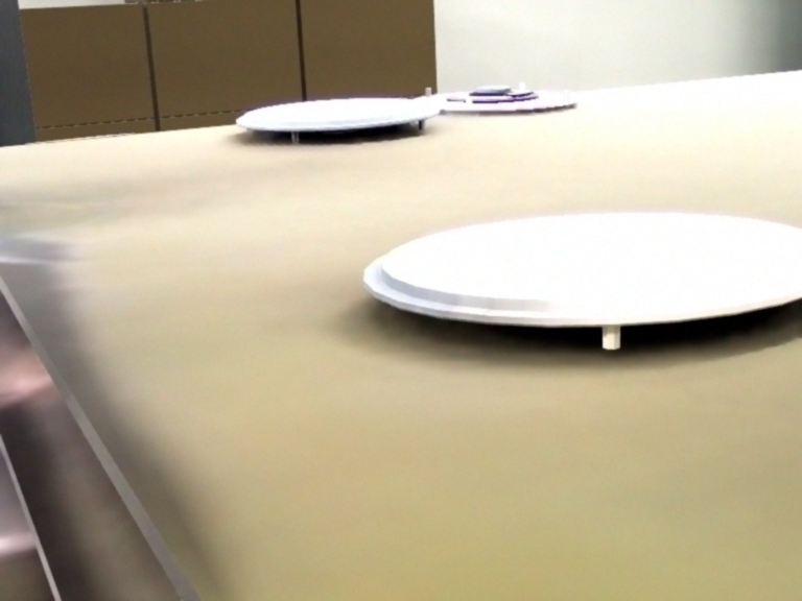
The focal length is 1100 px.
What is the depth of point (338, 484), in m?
0.13
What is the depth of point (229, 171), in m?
0.39
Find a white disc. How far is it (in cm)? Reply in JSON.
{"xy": [667, 254], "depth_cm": 19.8}
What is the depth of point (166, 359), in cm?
18.6
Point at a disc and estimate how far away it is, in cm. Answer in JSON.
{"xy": [292, 115], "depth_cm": 46.8}
